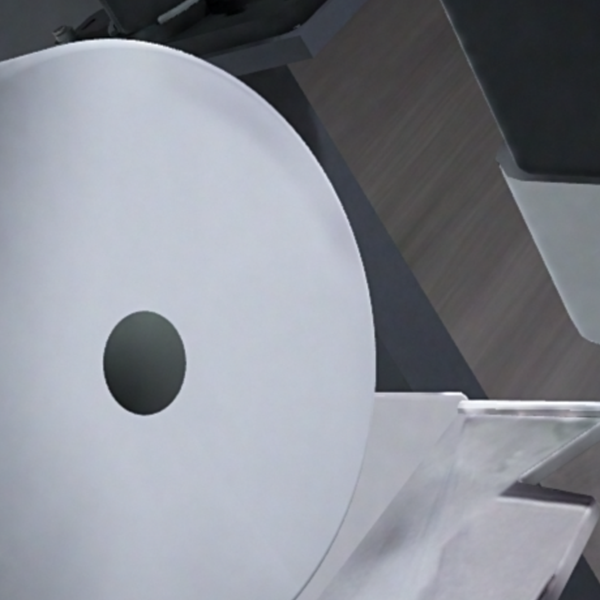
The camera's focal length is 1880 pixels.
Measured from the camera, the white wheel at x=33, y=527 is 273 mm away.
In this photo, of the surface at x=552, y=433 and the surface at x=38, y=375, the more distant one is the surface at x=552, y=433.
Checking the surface at x=381, y=313 against the surface at x=154, y=330, the one with less depth is the surface at x=154, y=330.
As far as I can tell, the surface at x=261, y=288 is 303 mm from the camera.
The distance between the lens and the surface at x=281, y=569 is 304 mm.
The camera's distance to the surface at x=154, y=235 comes out to 289 mm.
In the real scene, the white wheel at x=33, y=527 and the surface at x=154, y=235 are separated by 49 mm, point to point.
